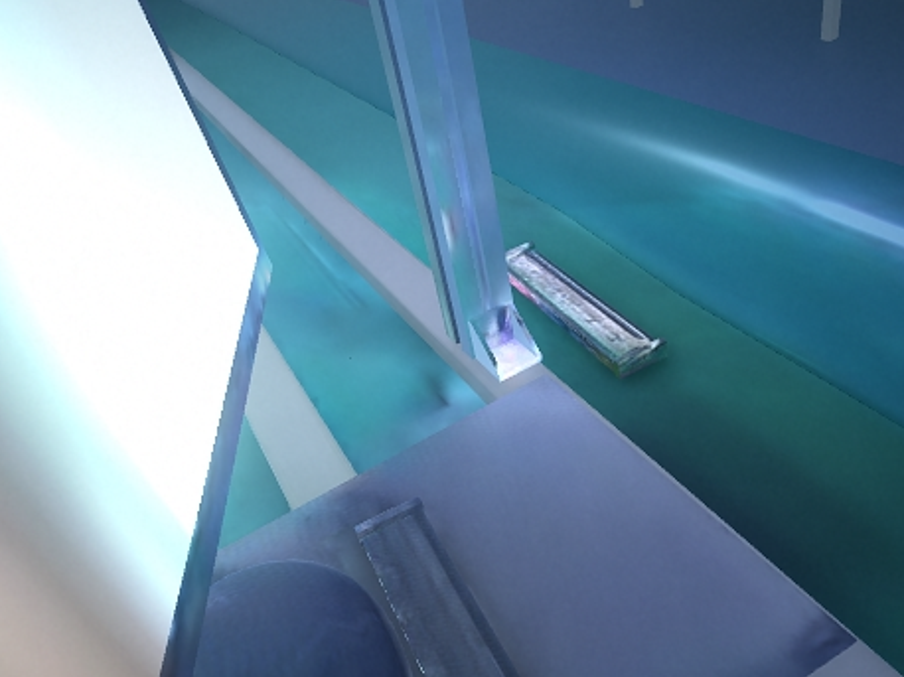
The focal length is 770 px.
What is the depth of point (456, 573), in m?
0.391
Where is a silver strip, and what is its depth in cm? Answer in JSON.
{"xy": [601, 328], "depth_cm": 55.8}
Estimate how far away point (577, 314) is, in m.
0.578
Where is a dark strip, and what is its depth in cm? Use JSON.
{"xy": [391, 547], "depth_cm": 40.9}
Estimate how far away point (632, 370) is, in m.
0.529
